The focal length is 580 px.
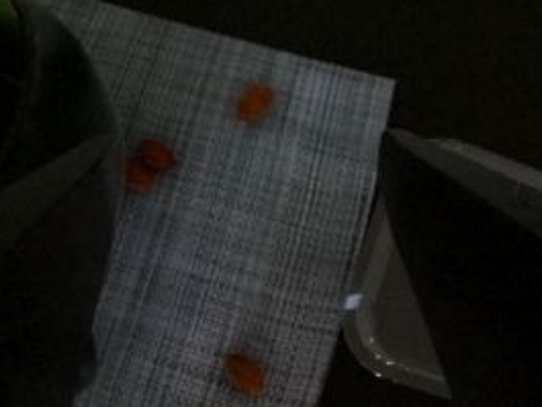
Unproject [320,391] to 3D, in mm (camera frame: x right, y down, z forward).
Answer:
(20, 72, 214)

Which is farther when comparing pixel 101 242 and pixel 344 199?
pixel 344 199

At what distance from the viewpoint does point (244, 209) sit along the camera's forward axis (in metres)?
0.23

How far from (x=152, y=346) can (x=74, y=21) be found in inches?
5.76

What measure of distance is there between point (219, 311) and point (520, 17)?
0.20 meters

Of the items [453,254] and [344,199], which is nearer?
[453,254]

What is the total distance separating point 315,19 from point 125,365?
168 mm

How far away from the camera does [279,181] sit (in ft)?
0.76

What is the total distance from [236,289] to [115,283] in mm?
47

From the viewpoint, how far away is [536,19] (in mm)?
261

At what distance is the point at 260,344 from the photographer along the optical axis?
217mm

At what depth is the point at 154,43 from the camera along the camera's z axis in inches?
9.53

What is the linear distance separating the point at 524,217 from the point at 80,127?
4.25 inches

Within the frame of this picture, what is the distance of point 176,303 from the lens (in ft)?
0.72

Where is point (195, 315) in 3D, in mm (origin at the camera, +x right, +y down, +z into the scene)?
(-28, 43, 218)

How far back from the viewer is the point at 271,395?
0.21 metres

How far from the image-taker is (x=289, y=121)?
238 mm

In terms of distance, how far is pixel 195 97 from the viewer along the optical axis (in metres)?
0.24

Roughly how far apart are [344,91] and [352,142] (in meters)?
0.02

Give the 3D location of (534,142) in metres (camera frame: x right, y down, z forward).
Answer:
(0.121, -0.024, 0.245)
